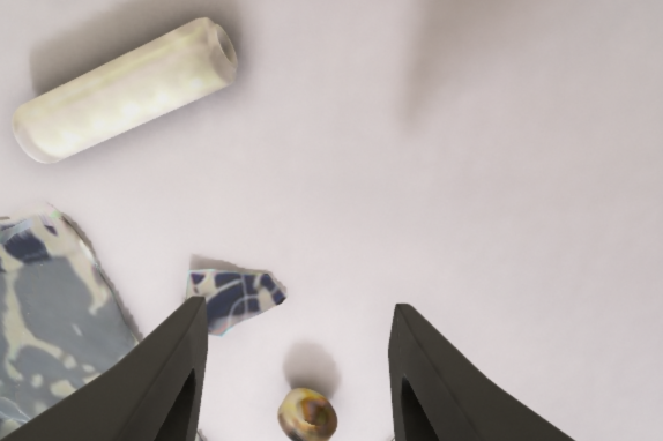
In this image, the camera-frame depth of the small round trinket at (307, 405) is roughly 169 millimetres.
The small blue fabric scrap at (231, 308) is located 51 millimetres from the end effector's fingertips.
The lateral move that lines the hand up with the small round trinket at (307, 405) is 3 millimetres right.
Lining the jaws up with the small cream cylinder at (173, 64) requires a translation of 29 millimetres left and 46 millimetres up.
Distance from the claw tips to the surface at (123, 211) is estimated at 69 millimetres.
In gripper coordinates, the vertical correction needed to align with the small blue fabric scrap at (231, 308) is 29 millimetres down.
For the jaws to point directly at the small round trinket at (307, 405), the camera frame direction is down.
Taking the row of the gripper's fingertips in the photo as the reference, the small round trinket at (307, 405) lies below it.
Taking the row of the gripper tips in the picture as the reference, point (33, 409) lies below it.
